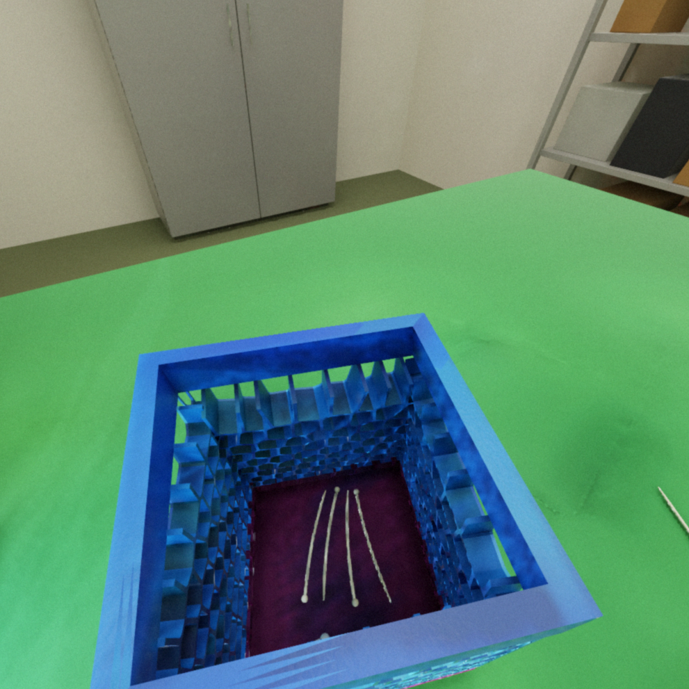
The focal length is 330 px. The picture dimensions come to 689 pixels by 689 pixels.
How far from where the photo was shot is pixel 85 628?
17.0 cm

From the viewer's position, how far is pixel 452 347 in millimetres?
373

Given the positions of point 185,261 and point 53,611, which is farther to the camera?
point 185,261

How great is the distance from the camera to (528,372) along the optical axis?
1.158ft

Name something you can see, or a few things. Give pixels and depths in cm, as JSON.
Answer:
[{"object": "blue mesh basket", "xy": [260, 479], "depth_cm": 20.7}]

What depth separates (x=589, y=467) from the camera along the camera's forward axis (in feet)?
0.914

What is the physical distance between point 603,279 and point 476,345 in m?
0.256

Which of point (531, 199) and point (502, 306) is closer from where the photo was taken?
point (502, 306)

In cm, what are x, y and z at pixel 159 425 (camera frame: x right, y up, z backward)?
(-5.6, -2.5, -9.3)

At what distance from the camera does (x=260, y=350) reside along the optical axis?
108 mm

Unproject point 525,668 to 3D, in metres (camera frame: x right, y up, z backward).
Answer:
(0.098, -0.180, -0.183)

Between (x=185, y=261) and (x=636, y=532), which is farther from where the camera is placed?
(x=185, y=261)

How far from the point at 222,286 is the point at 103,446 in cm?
24.3

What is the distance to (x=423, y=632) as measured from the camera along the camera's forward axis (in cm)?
5.9

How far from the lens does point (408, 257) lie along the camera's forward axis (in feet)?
1.686

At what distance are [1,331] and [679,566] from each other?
2.110 feet

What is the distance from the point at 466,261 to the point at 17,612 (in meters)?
0.580

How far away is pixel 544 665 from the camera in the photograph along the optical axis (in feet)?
0.606
